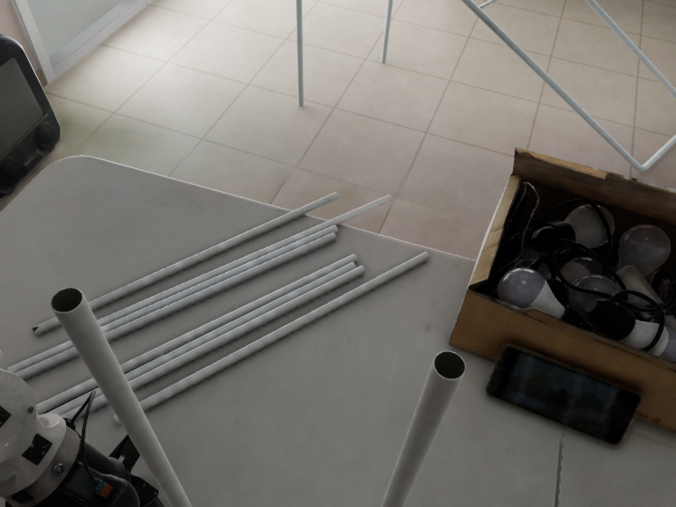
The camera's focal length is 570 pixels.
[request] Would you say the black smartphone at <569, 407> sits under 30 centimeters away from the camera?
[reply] Nope
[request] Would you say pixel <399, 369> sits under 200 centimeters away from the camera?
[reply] Yep
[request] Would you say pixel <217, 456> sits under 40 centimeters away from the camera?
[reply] Nope
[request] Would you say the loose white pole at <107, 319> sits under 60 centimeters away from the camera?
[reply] Nope
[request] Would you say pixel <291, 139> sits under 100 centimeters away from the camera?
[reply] Nope
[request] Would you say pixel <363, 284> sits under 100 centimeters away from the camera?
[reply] Yep
